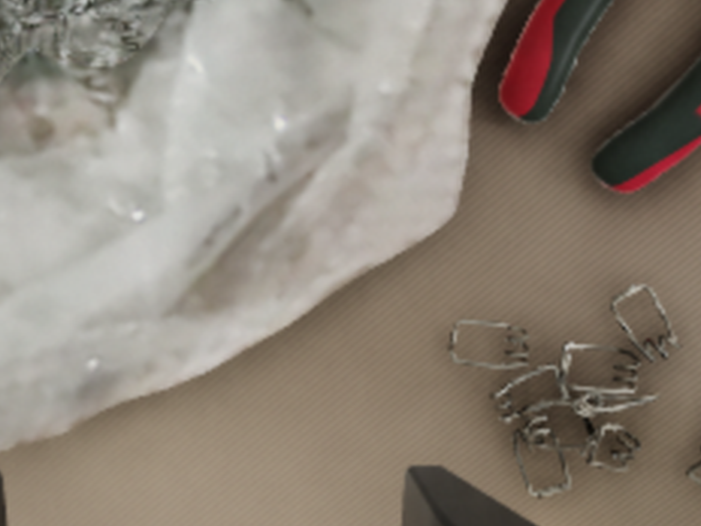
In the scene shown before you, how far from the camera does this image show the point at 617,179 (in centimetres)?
20.4

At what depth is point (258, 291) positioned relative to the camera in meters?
0.189

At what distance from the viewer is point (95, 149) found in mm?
191

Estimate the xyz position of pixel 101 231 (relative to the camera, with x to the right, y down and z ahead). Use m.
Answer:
(-0.064, -0.008, 0.183)

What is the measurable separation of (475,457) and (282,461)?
5.5cm

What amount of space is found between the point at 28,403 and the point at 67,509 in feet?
0.159

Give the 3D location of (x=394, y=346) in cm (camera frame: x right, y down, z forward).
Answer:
(1.0, 2.4, 21.8)

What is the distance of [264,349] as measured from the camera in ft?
0.706

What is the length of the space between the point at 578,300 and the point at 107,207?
0.130 meters

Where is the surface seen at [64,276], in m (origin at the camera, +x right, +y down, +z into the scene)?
(-0.074, 0.003, 0.184)

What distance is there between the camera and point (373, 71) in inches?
7.26

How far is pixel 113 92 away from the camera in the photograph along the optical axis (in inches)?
7.66

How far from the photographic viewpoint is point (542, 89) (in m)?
0.198

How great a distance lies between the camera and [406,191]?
0.611ft

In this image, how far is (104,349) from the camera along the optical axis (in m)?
0.194
